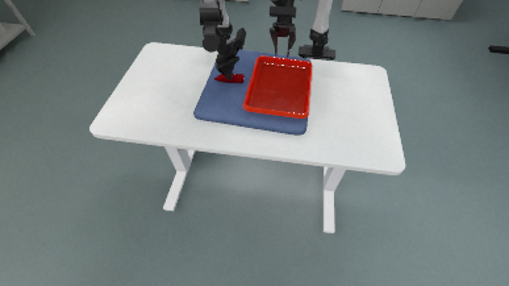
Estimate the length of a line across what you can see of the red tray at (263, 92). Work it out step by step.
Actual size ≈ 26.2 cm
Edge pixels: (248, 82), (311, 90)
Apparent size = √((311 − 248)² + (90 − 82)²) = 64 px
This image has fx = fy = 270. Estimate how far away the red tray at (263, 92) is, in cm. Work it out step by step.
Depth = focal length × actual size / apparent size = 270 × 26.2 / 64 = 110.5 cm
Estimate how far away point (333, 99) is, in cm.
114.8
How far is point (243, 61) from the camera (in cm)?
122.9
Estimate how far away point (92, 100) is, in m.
2.114
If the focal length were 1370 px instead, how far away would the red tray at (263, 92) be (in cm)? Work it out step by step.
Depth = focal length × actual size / apparent size = 1370 × 26.2 / 64 = 560.8 cm
